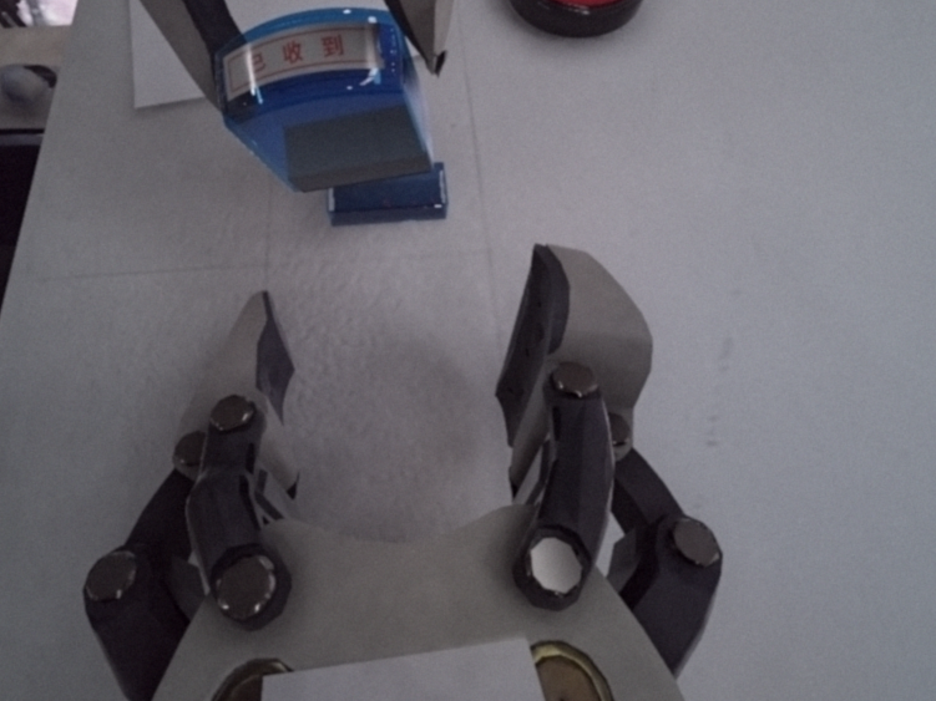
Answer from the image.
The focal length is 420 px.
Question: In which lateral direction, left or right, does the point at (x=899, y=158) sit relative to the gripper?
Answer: right

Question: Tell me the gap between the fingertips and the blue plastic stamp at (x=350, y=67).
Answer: 2.3 inches

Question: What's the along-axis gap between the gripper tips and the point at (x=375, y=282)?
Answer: 1.3 inches

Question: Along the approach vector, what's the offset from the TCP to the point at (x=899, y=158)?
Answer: 2.9 inches

